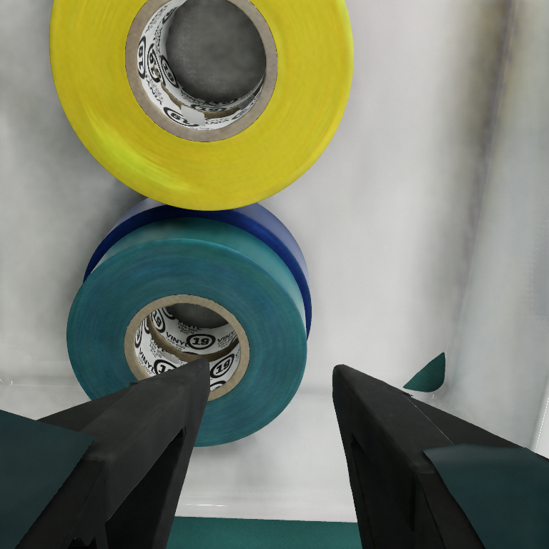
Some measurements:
Looking through the camera, the teal tape roll near (246,389) is about 18.6 cm away.
The camera sees the yellow tape roll near (296,134) at a depth of 15.4 cm.
In this image, the depth of the point at (66,503) is roughly 8.2 cm.
The teal tape roll near (246,389) and the point at (487,54) sit about 12.6 cm from each other.
From the yellow tape roll near (296,134) to the point at (66,503) it is 10.4 cm.
The camera sees the point at (98,508) at a depth of 8.8 cm.
Of the point at (426,6) and the point at (397,340), the one farther from the camera is the point at (397,340).
